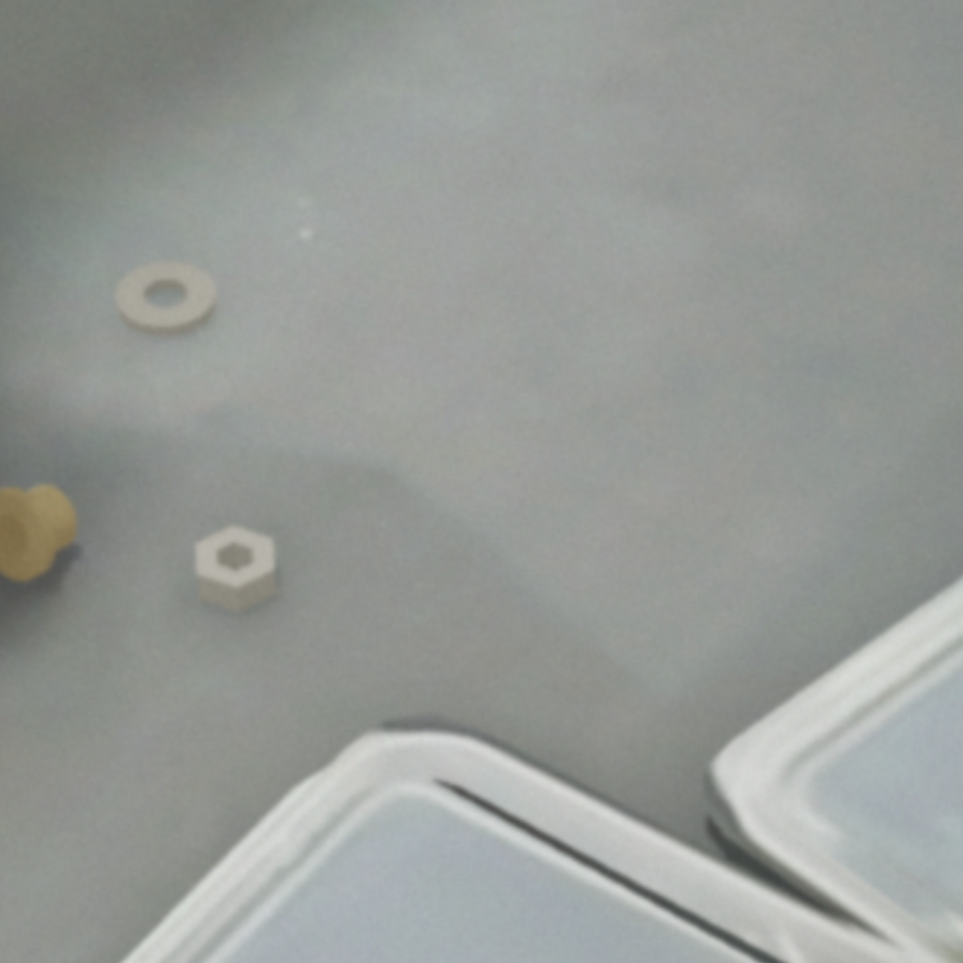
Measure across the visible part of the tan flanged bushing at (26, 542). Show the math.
Physical size ≈ 1.4 cm
Edges: (26, 490), (26, 579)
Size in the image = 579 − 490 = 89 px
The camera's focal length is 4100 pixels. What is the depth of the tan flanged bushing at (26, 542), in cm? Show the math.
Depth = focal length × physical size ÷ size in the image = 4100 × 1.4 ÷ 89 = 64.5 cm
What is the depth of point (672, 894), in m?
0.545
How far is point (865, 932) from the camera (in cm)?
53.4
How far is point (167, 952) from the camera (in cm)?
54.1
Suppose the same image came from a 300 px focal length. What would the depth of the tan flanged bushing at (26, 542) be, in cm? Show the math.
Depth = focal length × physical size ÷ size in the image = 300 × 1.4 ÷ 89 = 4.7 cm
